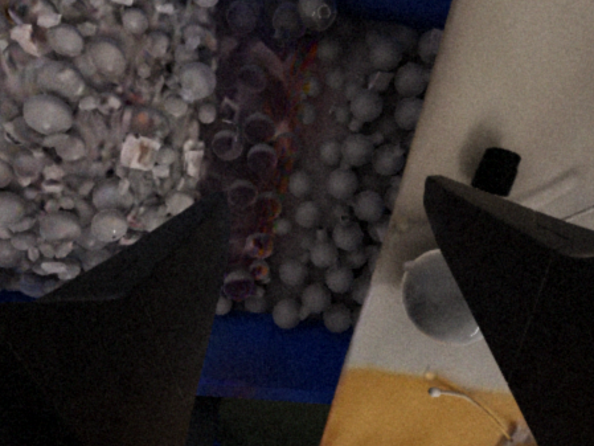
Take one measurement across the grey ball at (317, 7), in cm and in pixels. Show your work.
Physical size: about 3.7 cm
Edge pixels: (297, 7), (336, 7)
Size in the image = 336 - 297 = 39 px
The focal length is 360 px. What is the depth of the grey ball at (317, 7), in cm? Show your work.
Depth = focal length * physical size / size in the image = 360 * 3.7 / 39 = 34.2 cm
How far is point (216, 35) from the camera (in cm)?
37.4
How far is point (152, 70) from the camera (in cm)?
34.5
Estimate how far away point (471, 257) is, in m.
0.087
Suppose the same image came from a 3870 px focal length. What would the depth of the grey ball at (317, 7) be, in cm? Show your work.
Depth = focal length * physical size / size in the image = 3870 * 3.7 / 39 = 367.2 cm
